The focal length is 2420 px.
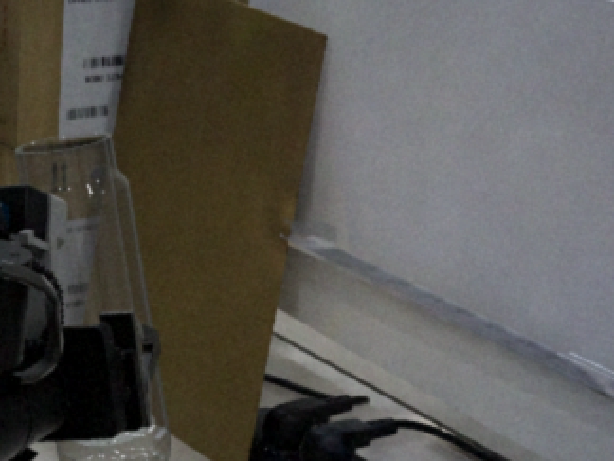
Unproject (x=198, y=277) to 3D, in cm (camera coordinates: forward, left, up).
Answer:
(165.8, 7.5, -3.2)

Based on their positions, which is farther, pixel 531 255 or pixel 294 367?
pixel 294 367

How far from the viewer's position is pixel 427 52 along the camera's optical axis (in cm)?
147.6

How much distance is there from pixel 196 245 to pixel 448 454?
0.230 meters

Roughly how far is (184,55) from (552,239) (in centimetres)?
37.0

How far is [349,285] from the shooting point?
1.567 meters

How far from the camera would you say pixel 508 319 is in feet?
4.743

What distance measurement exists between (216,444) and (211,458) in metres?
0.012

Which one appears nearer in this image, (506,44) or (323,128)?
(506,44)

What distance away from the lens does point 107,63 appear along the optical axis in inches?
68.39

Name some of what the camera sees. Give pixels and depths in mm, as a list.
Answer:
- black plug (317,444): 1595 mm

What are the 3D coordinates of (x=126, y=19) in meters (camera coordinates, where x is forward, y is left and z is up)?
(1.736, 0.130, 0.151)

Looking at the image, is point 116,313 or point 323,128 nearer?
point 116,313

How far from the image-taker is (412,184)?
1.503 m

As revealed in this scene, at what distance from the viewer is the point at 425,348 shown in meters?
1.513

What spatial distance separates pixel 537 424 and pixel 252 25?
0.350 metres

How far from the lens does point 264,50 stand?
1.599m

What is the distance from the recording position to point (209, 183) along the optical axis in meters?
1.647
